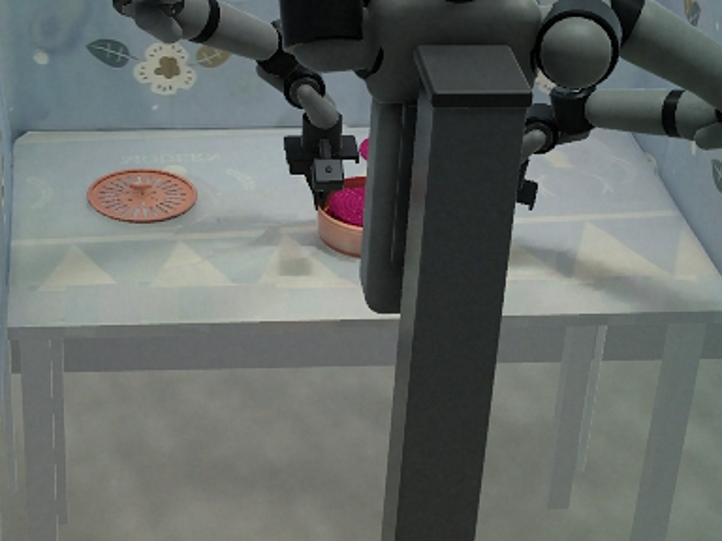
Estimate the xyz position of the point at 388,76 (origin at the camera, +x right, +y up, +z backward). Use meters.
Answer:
(0.031, 0.222, -1.991)

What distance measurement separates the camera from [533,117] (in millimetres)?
2382

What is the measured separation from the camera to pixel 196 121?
9.162 feet

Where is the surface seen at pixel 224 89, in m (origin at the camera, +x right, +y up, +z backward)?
(-0.217, 0.288, -2.770)

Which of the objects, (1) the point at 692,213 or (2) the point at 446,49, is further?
(1) the point at 692,213

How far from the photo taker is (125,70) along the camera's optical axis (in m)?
2.73

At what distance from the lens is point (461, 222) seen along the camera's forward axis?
6.353 feet

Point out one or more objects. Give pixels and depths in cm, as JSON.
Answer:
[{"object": "pink slotted lid", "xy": [138, 200], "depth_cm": 258.9}]

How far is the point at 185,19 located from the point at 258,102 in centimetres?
60.1

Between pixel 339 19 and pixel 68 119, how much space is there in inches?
36.18

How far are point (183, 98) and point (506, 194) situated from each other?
0.97 m

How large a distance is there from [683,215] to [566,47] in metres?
0.77

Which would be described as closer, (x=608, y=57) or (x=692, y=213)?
(x=608, y=57)

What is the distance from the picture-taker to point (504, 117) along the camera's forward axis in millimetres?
1875

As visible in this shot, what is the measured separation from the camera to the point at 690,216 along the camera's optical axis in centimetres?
262.6

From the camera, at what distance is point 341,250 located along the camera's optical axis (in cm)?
248.3

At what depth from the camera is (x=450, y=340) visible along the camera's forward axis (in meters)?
2.02

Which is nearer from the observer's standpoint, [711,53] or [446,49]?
[446,49]
